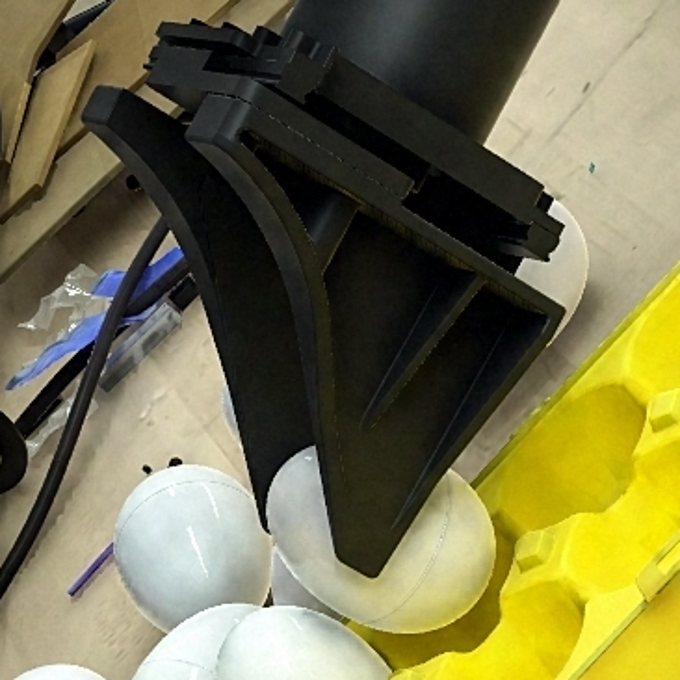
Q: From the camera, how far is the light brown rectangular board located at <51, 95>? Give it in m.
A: 1.39 metres.
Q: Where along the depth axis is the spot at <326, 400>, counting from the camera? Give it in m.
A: 0.91 metres.
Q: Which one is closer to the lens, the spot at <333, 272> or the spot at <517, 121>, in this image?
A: The spot at <333, 272>.
